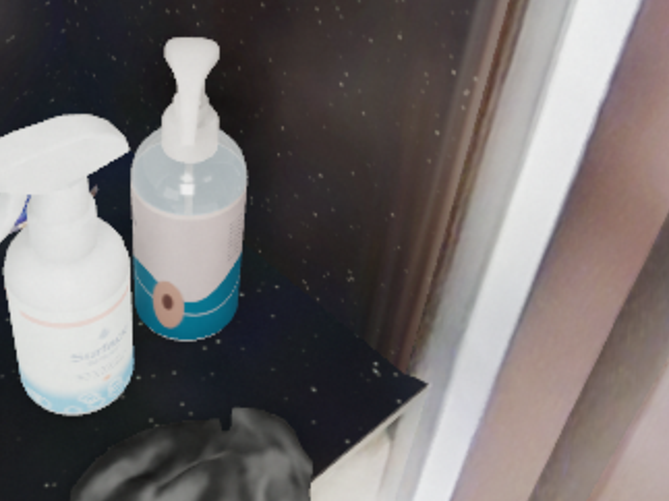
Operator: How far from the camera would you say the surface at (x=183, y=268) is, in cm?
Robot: 55.3
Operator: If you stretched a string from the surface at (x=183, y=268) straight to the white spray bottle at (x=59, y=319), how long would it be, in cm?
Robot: 8.4
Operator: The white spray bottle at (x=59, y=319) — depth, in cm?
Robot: 49.4
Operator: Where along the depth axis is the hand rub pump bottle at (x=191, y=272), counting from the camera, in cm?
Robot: 55.6
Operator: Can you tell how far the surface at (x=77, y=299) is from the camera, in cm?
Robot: 48.8
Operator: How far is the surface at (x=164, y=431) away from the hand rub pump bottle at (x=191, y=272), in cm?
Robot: 9.0
